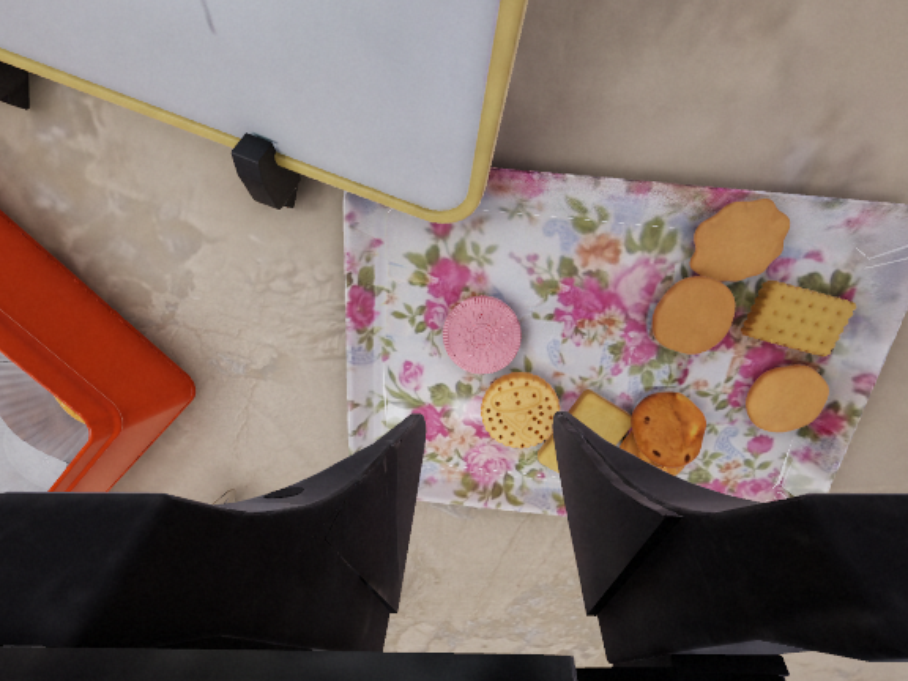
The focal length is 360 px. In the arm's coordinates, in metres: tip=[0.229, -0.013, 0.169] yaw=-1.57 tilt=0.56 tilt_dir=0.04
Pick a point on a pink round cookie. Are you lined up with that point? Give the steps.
Pink round cookie: pixel (484, 323)
Where the gripper would land: (492, 360)
Error right in the picture ≈ -0.004 m
Error up in the picture ≈ 0.021 m
Picture right, in the arm's axes = (cos(yaw), sin(yaw)) = (cos(-1.57), sin(-1.57)) = (0.001, -1.000)
Picture up, in the arm's axes = (-sin(yaw), cos(yaw)) = (1.000, 0.001)
Move = error right · picture right + error up · picture up = -0.004 · (0.001, -1.000) + 0.021 · (1.000, 0.001) = (0.021, 0.004) m
New position = tip + move = (0.229, -0.013) + (0.021, 0.004) = (0.250, -0.009) m
Distance to move = √(0.021² + 0.004²) = 0.021 m
Lined up (within 0.02 m)? 0.021 ≥ 0.02, so no
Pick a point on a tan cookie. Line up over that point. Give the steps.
Tan cookie: pixel (727, 257)
Where the gripper would land: (492, 360)
Error right in the picture ≈ 0.123 m
Error up in the picture ≈ 0.056 m
Picture right, in the arm's axes = (cos(yaw), sin(yaw)) = (cos(-1.57), sin(-1.57)) = (0.001, -1.000)
Picture up, in the arm's axes = (-sin(yaw), cos(yaw)) = (1.000, 0.001)
Move = error right · picture right + error up · picture up = 0.123 · (0.001, -1.000) + 0.056 · (1.000, 0.001) = (0.056, -0.123) m
New position = tip + move = (0.229, -0.013) + (0.056, -0.123) = (0.285, -0.136) m
Distance to move = √(0.056² + (-0.123)²) = 0.135 m
Lined up to begin with (within 0.02 m)? 0.135 ≥ 0.02, so no
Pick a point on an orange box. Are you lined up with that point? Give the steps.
Orange box: pixel (92, 336)
Where the gripper would land: (492, 360)
Error right in the picture ≈ -0.228 m
Error up in the picture ≈ 0.018 m
Picture right, in the arm's axes = (cos(yaw), sin(yaw)) = (cos(-1.57), sin(-1.57)) = (0.001, -1.000)
Picture up, in the arm's axes = (-sin(yaw), cos(yaw)) = (1.000, 0.001)
Move = error right · picture right + error up · picture up = -0.228 · (0.001, -1.000) + 0.018 · (1.000, 0.001) = (0.018, 0.228) m
New position = tip + move = (0.229, -0.013) + (0.018, 0.228) = (0.247, 0.215) m
Distance to move = √(0.018² + 0.228²) = 0.229 m
Lined up (within 0.02 m)? 0.229 ≥ 0.02, so no
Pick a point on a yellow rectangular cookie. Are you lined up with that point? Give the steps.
Yellow rectangular cookie: pixel (787, 317)
Where the gripper would land: (492, 360)
Error right in the picture ≈ 0.161 m
Error up in the picture ≈ 0.024 m
Picture right, in the arm's axes = (cos(yaw), sin(yaw)) = (cos(-1.57), sin(-1.57)) = (0.001, -1.000)
Picture up, in the arm's axes = (-sin(yaw), cos(yaw)) = (1.000, 0.001)
Move = error right · picture right + error up · picture up = 0.161 · (0.001, -1.000) + 0.024 · (1.000, 0.001) = (0.024, -0.161) m
New position = tip + move = (0.229, -0.013) + (0.024, -0.161) = (0.253, -0.174) m
Distance to move = √(0.024² + (-0.161)²) = 0.163 m
Lined up (within 0.02 m)? 0.163 ≥ 0.02, so no
